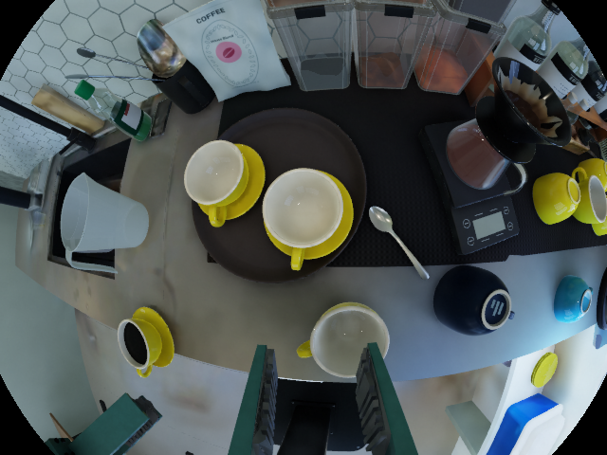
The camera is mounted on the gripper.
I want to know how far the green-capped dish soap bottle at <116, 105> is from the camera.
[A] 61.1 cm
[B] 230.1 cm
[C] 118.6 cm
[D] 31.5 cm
D
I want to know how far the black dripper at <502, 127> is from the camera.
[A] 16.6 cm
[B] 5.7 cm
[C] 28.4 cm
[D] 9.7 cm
A
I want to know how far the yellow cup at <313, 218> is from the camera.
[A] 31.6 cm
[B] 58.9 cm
A
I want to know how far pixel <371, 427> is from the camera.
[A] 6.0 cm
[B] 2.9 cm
A
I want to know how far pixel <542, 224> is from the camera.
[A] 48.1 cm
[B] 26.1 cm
B
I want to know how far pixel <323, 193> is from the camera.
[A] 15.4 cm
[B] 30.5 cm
B
